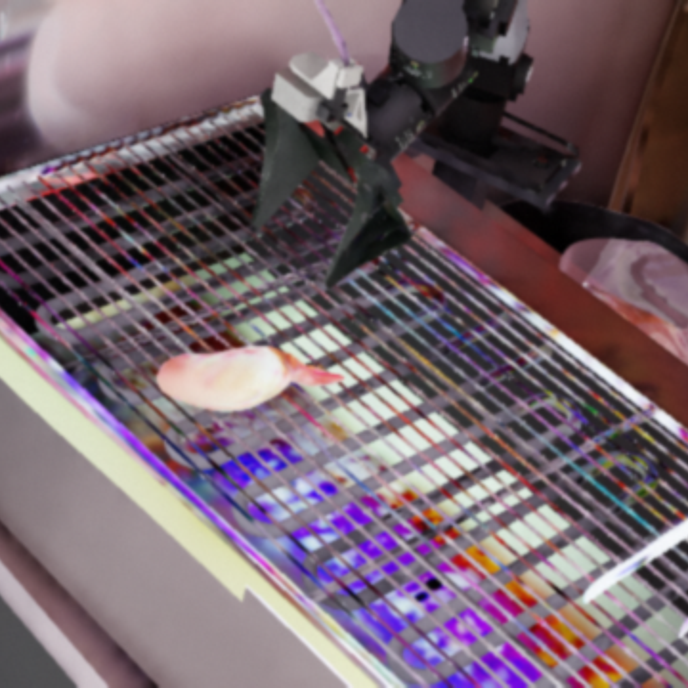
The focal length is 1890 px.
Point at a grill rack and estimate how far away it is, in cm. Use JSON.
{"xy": [413, 541], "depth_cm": 143.9}
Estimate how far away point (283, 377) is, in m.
1.502
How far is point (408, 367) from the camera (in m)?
1.619
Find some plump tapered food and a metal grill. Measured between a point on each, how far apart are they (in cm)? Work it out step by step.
Plump tapered food: at (245, 367), depth ≈ 148.4 cm
Metal grill: at (201, 625), depth ≈ 143.9 cm
Difference in the image plane ≈ 19.8 cm
Depth difference = 148.4 - 143.9 = 4.5 cm
Distance = sqrt(difference in the image plane^2 + depth difference^2) = sqrt(19.8^2 + 4.5^2) = 20.3 cm
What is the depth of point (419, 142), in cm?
203.5
